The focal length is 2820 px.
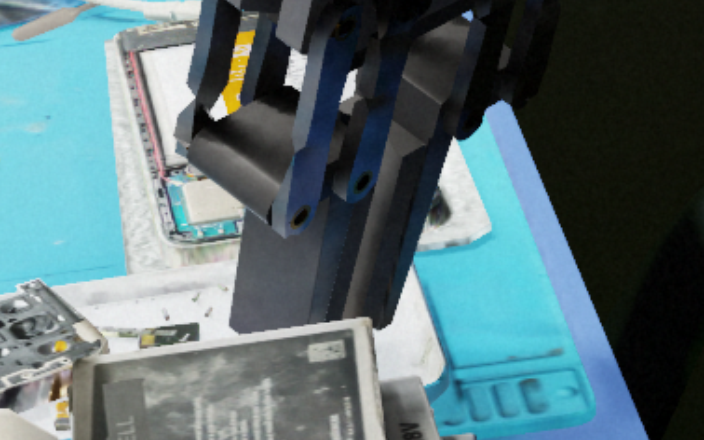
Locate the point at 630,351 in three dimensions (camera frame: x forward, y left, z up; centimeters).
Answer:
(113.3, -11.2, -5.3)

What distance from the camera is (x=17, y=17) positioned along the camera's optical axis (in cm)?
89.3

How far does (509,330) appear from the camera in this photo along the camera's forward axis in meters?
0.673

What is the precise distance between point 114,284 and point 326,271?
0.343 ft

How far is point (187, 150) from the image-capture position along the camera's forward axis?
23.17 inches

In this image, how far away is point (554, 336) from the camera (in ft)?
2.193

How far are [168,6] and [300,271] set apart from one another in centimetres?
27.5

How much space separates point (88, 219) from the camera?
2.475 ft

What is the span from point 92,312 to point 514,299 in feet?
0.345

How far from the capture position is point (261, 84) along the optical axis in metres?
0.597

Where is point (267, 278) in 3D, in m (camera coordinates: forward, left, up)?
(0.626, 0.019, -0.013)

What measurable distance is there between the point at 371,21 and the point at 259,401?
0.080 meters

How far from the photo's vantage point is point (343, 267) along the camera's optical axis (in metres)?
0.622

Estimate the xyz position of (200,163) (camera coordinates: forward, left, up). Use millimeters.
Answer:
(586, 32, 12)

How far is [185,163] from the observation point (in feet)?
2.481

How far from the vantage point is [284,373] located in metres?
0.558

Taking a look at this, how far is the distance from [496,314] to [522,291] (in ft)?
0.042

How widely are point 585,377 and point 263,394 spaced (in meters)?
0.120
